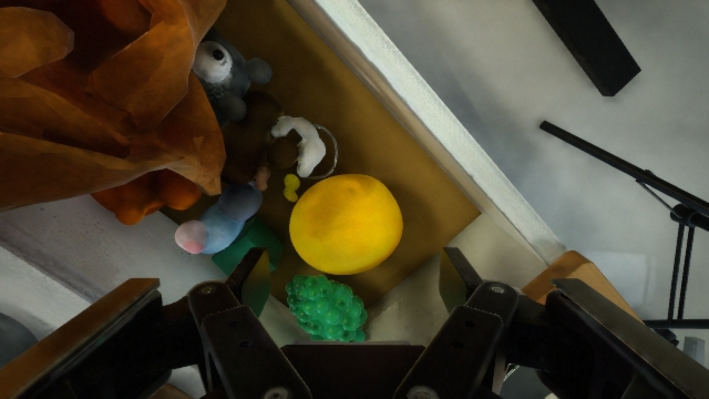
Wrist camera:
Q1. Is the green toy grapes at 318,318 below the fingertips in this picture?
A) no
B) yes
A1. B

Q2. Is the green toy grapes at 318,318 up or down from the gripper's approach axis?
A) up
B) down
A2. B

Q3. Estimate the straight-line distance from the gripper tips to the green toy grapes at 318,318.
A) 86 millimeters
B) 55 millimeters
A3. A

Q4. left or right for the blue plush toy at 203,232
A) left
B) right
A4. A

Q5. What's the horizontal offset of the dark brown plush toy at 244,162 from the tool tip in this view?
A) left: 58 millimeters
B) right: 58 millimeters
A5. A

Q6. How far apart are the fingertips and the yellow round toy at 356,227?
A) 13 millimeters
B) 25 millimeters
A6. B

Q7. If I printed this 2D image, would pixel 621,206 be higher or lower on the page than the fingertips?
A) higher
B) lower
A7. A

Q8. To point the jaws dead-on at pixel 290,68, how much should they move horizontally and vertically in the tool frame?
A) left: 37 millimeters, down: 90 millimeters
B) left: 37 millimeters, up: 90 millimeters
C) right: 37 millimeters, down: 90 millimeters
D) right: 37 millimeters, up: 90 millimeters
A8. B

